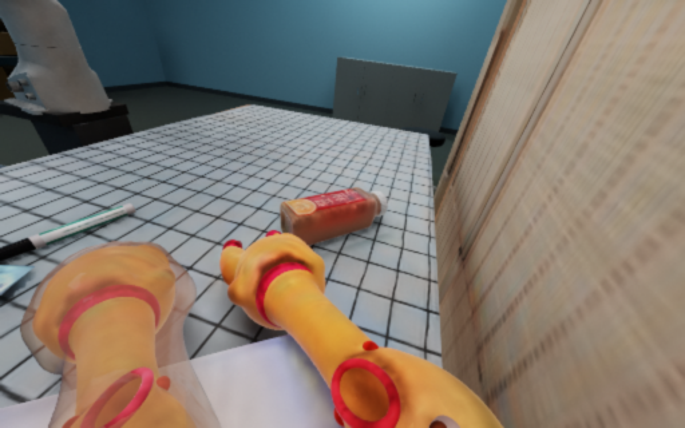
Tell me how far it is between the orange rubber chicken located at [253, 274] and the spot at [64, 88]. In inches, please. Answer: approximately 32.4 inches
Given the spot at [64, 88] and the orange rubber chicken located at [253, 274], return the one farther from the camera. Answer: the spot at [64, 88]
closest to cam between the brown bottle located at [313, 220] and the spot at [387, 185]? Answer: the brown bottle located at [313, 220]
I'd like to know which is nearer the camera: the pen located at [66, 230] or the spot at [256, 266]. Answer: the spot at [256, 266]
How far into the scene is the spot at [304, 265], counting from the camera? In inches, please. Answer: approximately 6.9 inches
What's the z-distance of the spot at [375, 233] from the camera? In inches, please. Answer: approximately 15.1 inches
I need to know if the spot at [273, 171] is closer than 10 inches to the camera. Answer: no
